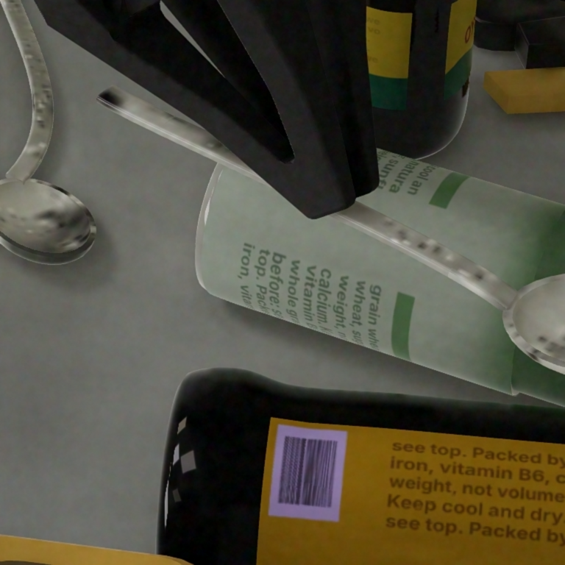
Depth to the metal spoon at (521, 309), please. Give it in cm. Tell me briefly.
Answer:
The metal spoon at (521, 309) sits 43.5 cm from the camera.
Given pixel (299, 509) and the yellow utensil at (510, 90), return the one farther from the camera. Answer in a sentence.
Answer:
Out of pixel (299, 509) and the yellow utensil at (510, 90), the one further from the camera is the yellow utensil at (510, 90).
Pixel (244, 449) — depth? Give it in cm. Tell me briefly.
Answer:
The depth of pixel (244, 449) is 46.8 cm.
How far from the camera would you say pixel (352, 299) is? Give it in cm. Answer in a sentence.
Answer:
In this image, the depth of pixel (352, 299) is roughly 54.0 cm.
